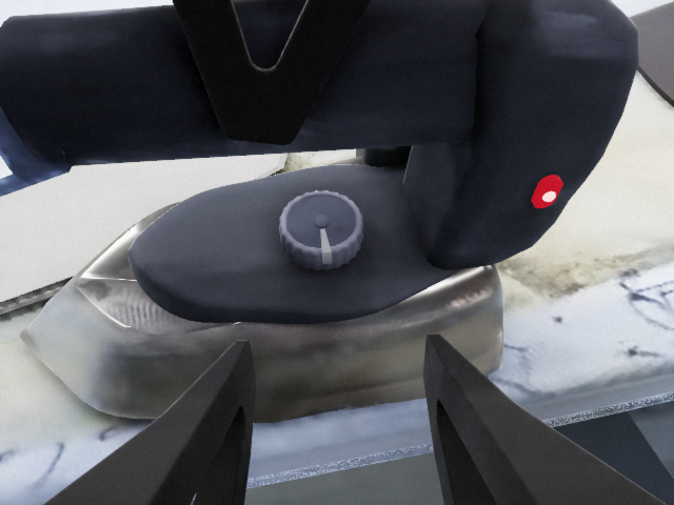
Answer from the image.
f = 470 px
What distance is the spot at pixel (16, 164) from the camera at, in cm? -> 10.5 centimetres.
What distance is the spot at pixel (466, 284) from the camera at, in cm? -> 14.9 centimetres.
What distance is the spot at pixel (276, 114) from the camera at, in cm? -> 9.5 centimetres.
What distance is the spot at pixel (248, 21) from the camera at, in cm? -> 9.7 centimetres.
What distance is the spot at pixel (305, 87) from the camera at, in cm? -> 9.3 centimetres.
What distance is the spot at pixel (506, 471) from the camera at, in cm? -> 6.2 centimetres.
